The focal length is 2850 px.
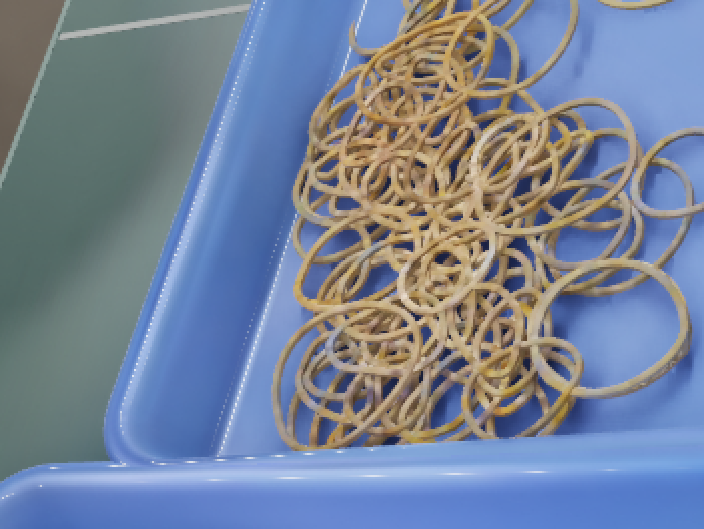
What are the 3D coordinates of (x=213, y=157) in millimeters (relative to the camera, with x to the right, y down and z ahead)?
(-42, -32, 861)

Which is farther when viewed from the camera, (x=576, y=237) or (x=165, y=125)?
(x=165, y=125)

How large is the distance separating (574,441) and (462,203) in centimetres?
12.6

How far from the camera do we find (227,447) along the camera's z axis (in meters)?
0.82

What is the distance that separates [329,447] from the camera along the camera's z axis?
790mm

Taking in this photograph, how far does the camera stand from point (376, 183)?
33.46 inches

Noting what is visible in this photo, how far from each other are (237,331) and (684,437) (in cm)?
18.4

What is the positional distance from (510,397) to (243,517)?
0.08 meters

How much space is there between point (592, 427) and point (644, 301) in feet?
0.14

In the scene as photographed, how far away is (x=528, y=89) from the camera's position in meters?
0.85

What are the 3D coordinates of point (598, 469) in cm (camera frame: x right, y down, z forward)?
(6.2, 5.1, 71.3)

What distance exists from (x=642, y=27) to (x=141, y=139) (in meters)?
0.18

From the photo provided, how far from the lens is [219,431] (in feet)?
2.72

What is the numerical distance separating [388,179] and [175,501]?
0.430 ft

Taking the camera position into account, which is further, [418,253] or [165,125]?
[165,125]

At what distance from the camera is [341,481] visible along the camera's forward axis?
75.6cm

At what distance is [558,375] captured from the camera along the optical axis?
0.77 meters

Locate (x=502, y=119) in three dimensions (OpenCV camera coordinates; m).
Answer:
(0.045, -0.043, 0.844)

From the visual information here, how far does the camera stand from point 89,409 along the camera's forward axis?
34.20 inches

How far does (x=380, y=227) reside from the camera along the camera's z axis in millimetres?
847
